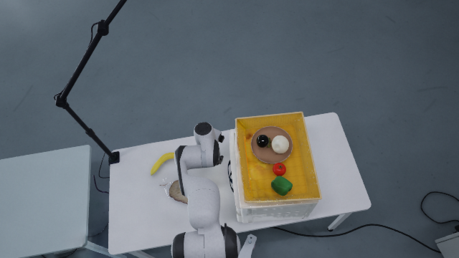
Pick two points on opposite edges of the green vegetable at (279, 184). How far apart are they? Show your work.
True size ≈ 8.0 cm
Edge pixels: (273, 179), (288, 191)
Size in the image = sqrt((288 - 273)^2 + (191 - 179)^2) = 19 px
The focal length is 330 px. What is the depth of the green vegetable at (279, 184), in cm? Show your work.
Depth = focal length * true size / size in the image = 330 * 8.0 / 19 = 138.9 cm
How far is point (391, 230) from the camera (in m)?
2.375
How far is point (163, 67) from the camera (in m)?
3.212
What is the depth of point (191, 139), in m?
1.975
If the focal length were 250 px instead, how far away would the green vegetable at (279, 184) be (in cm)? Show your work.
Depth = focal length * true size / size in the image = 250 * 8.0 / 19 = 105.3 cm
